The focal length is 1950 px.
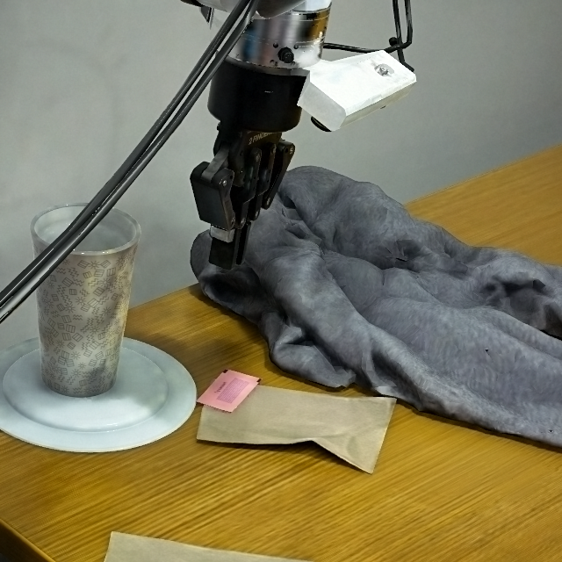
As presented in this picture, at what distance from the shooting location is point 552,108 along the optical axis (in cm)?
244.1

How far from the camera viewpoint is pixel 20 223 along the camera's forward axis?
188.3 cm

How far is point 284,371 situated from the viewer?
171.5 centimetres

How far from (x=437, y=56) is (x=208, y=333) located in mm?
603

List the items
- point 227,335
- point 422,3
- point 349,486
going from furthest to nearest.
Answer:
point 422,3 → point 227,335 → point 349,486

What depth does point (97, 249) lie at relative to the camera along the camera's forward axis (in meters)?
1.64

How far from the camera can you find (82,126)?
1888mm

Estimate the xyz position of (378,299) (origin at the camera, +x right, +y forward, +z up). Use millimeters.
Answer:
(89, 1778, -16)

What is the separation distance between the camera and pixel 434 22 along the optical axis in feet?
7.22

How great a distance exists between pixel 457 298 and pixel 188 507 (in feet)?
1.36

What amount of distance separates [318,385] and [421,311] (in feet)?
0.38

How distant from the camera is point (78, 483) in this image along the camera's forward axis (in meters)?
1.55

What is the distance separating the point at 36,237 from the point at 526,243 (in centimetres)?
60.6

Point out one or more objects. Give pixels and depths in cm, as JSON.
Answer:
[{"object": "pink packet", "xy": [219, 393], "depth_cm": 167.7}, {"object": "brown napkin", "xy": [265, 408], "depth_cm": 166.8}]

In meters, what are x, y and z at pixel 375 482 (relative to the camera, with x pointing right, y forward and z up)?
(0.077, 1.588, -0.164)

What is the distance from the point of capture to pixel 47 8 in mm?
1794

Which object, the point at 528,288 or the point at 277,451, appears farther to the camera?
the point at 528,288

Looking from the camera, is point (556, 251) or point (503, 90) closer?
point (556, 251)
